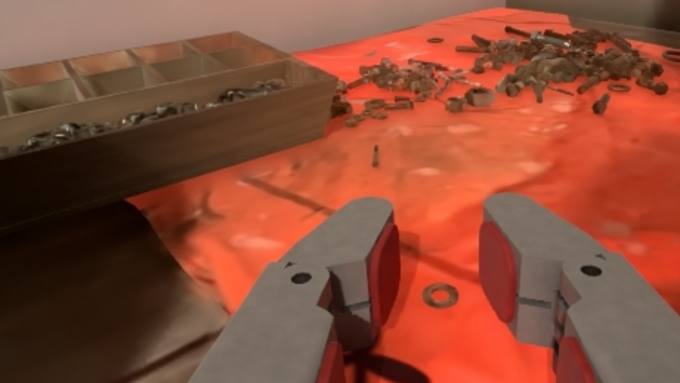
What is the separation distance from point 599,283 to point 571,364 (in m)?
0.027

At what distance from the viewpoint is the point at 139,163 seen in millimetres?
306

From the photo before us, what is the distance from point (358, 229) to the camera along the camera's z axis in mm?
177

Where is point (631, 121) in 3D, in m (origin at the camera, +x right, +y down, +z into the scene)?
(0.214, -0.051, 0.351)

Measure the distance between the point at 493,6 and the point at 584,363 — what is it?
0.751m

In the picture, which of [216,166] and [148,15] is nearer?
[216,166]

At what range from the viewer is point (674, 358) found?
106 millimetres

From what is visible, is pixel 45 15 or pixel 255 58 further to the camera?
pixel 45 15

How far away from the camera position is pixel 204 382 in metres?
0.119

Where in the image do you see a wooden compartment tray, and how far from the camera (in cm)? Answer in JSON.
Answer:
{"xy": [33, 187], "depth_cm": 28.4}

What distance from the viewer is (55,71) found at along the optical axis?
43.9 cm

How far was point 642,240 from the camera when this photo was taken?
0.229m

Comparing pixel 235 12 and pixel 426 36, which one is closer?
pixel 235 12

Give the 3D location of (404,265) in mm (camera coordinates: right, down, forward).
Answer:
(30, 33, 233)

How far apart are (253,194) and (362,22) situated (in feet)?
1.357

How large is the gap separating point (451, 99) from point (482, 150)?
7.7cm

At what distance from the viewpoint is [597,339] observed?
115 mm

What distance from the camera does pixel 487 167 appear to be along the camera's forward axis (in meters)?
0.309
